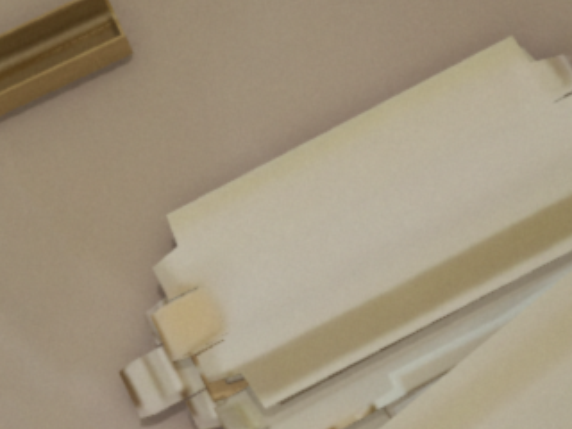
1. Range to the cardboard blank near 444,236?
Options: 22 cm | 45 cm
45 cm
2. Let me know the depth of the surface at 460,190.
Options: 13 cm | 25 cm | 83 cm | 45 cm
45 cm
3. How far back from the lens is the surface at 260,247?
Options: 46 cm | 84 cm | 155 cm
46 cm
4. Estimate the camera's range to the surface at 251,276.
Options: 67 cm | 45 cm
45 cm
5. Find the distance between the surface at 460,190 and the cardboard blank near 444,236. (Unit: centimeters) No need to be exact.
2 cm
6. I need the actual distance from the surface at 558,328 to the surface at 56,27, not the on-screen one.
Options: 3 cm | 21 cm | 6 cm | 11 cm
21 cm
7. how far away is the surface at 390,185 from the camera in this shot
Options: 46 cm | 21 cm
46 cm
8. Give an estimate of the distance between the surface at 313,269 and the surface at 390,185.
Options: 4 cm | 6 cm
4 cm
